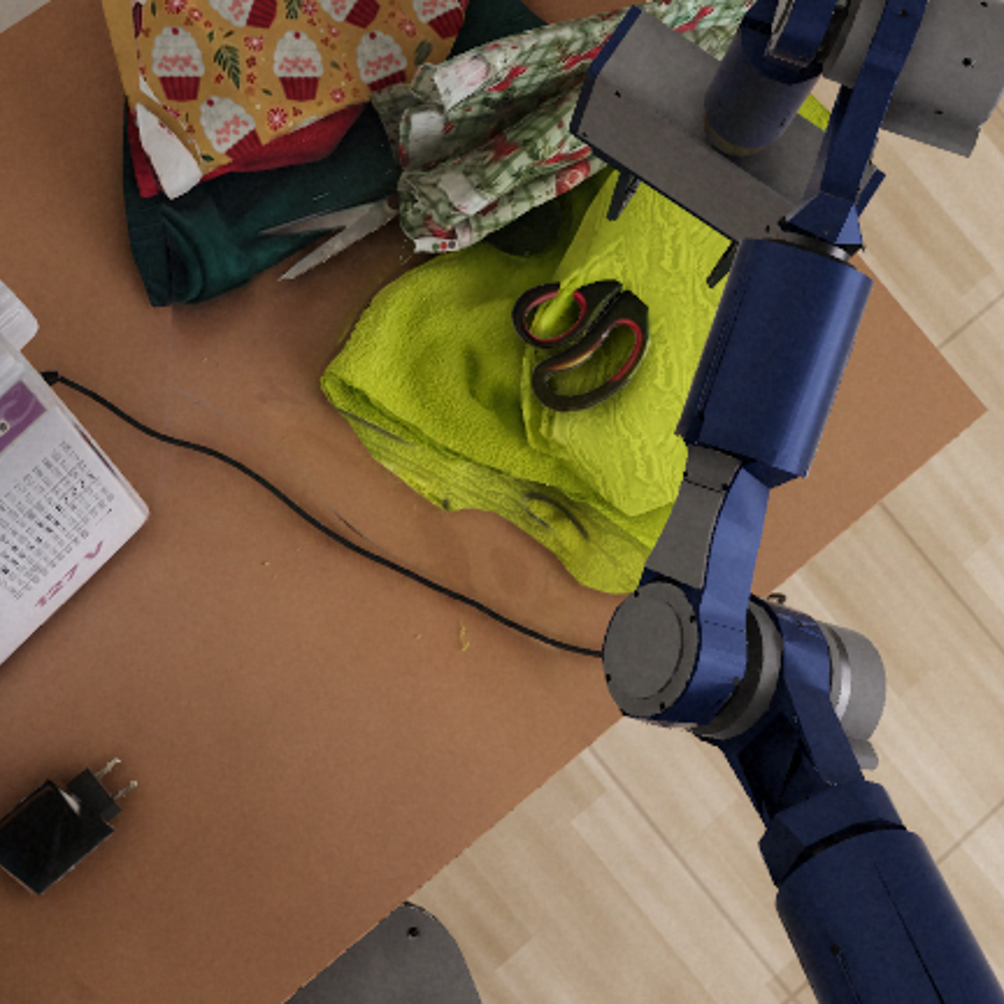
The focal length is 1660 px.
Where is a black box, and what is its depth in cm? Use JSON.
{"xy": [47, 821], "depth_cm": 99.8}
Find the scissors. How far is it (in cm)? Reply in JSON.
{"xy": [352, 219], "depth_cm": 110.4}
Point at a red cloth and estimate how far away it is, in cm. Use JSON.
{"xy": [328, 128], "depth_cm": 108.4}
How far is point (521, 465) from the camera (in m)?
1.086
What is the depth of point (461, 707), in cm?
107.6
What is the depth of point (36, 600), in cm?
99.0
